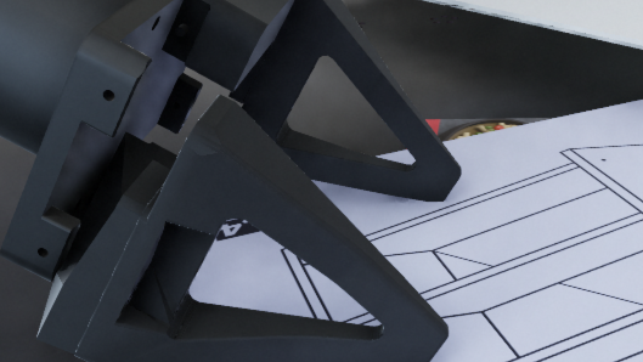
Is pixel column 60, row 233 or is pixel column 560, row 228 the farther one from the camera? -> pixel column 560, row 228
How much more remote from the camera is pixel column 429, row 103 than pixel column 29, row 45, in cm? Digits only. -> 17.8
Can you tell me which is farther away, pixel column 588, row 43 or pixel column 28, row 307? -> pixel column 588, row 43
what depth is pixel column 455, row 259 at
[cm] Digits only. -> 25.6
